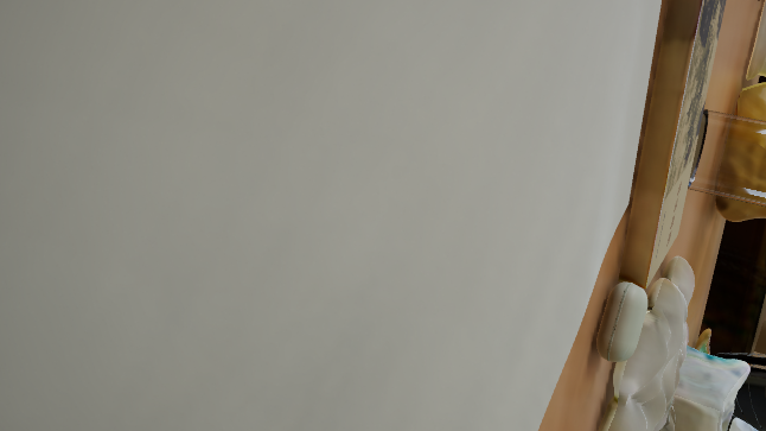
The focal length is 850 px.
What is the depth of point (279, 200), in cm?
8.2
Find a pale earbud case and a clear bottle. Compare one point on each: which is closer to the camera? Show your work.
Pale earbud case: at (616, 334), depth: about 52.3 cm
Clear bottle: at (721, 160), depth: about 66.6 cm
Comparison: 52.3 < 66.6
Answer: pale earbud case
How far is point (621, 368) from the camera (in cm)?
61.4
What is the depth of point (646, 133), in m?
0.515
